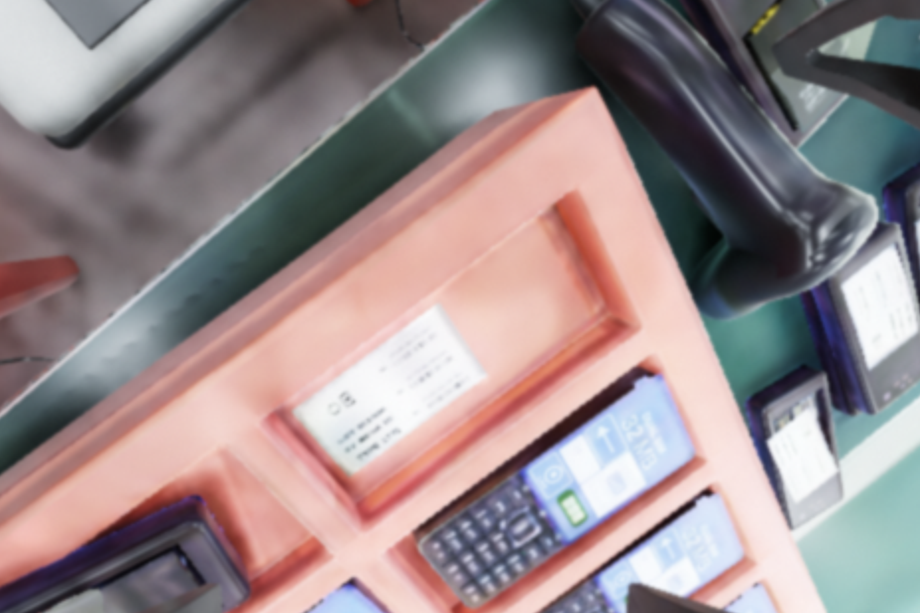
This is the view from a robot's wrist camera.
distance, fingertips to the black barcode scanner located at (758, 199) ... 0.205 m
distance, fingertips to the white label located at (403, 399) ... 0.083 m
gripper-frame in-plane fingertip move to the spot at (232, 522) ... left by 0.065 m, down by 0.016 m
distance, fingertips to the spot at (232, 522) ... 0.099 m
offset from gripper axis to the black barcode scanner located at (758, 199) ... right by 0.140 m, up by 0.104 m
